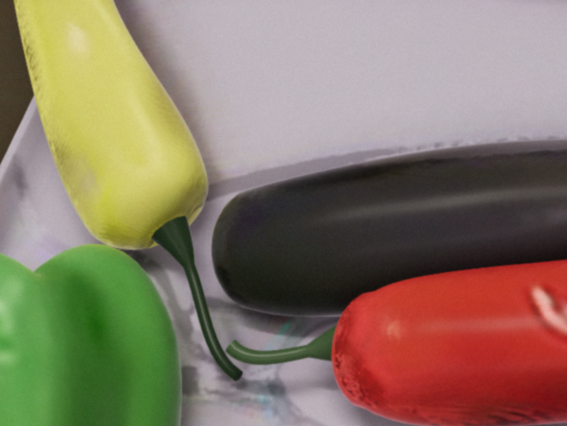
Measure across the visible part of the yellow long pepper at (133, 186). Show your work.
Actual span ~ 3.8 cm
Edges: (75, 210), (202, 159)
Span in the image = sqrt((202 - 75)**2 + (210 - 159)**2) = 137 px
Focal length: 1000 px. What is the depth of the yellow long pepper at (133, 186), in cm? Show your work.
Distance = focal length * actual span / span in the image = 1000 * 3.8 / 137 = 27.7 cm
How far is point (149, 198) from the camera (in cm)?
27.2
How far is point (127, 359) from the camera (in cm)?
23.6
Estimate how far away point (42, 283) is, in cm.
23.6
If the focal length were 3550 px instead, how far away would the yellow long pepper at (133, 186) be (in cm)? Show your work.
Distance = focal length * actual span / span in the image = 3550 * 3.8 / 137 = 98.5 cm
